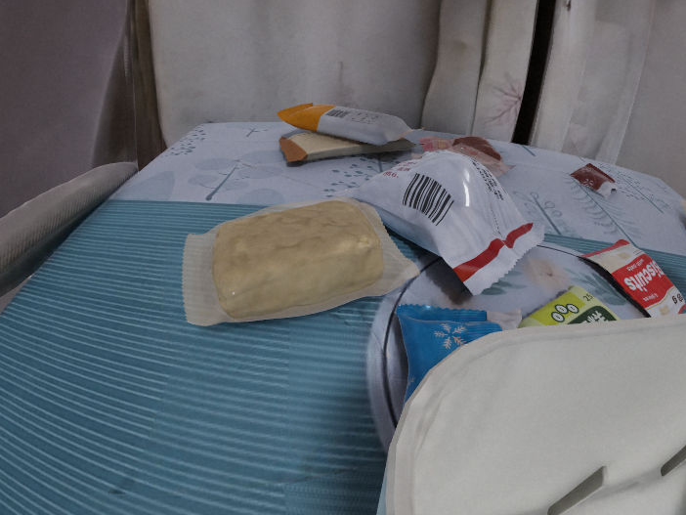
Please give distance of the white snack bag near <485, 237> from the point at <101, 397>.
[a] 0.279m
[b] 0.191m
b
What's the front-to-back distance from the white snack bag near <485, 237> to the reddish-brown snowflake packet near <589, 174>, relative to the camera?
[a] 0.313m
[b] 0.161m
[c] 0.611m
b
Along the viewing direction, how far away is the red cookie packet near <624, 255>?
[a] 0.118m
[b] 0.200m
b
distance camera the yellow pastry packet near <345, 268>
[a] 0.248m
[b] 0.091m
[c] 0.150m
c
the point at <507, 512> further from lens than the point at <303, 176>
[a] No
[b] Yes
a
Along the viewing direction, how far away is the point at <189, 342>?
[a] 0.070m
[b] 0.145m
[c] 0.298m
b
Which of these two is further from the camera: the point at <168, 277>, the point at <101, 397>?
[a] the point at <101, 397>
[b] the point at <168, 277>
b
